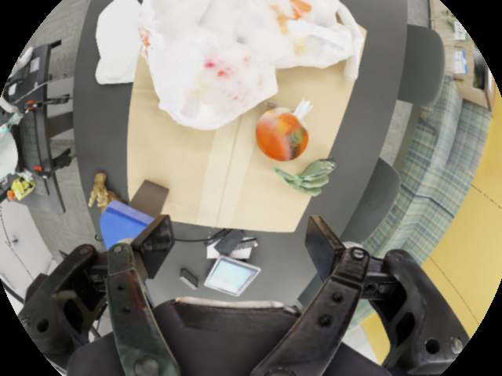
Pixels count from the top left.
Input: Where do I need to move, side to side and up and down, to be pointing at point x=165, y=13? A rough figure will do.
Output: Jog 0.07 m to the left and 0.17 m up.
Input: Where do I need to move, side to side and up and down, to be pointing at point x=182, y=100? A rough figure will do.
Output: Jog 0.06 m to the left and 0.09 m up.
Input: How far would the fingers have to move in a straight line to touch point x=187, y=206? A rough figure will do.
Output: It's 0.23 m.
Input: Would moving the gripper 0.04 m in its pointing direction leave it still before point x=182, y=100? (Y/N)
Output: Y
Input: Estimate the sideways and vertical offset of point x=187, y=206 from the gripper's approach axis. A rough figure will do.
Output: The alignment correction needed for point x=187, y=206 in the tool frame is 0.11 m to the left and 0.07 m down.
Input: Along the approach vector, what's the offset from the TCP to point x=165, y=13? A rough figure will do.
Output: Still 0.03 m.
